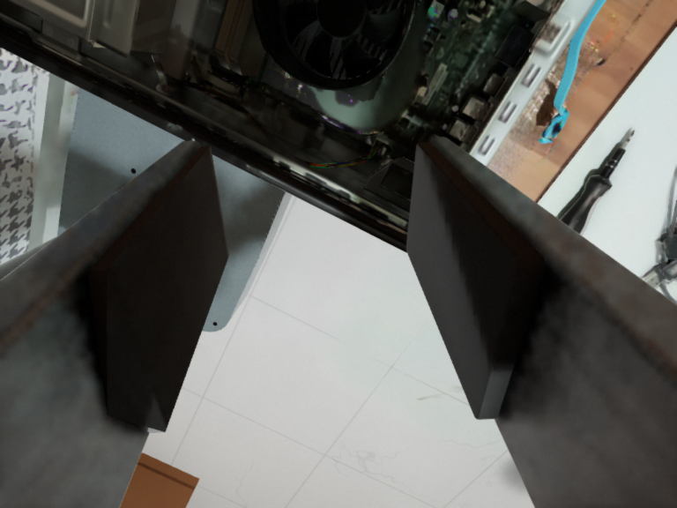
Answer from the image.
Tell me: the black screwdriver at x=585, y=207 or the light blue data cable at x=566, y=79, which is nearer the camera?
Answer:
light blue data cable
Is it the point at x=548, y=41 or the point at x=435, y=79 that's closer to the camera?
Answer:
point at x=548, y=41
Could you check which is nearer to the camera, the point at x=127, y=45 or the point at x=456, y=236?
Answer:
point at x=456, y=236
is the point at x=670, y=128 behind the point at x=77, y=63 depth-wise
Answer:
Yep.
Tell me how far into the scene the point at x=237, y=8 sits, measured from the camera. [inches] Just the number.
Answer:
10.1
